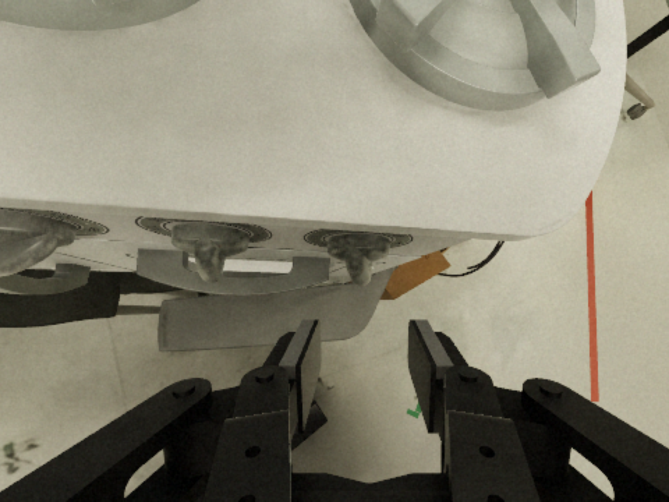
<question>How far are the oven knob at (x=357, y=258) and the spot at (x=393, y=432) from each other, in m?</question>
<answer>about 1.016m</answer>
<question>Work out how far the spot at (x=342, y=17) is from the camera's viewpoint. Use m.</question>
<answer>about 0.133m</answer>
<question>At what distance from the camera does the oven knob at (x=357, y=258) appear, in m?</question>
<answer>about 0.152m</answer>
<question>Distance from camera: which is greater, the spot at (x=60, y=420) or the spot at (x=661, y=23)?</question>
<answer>the spot at (x=661, y=23)</answer>
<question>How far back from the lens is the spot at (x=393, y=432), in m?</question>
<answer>about 0.970m</answer>
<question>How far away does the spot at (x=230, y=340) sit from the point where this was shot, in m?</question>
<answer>about 0.325m</answer>
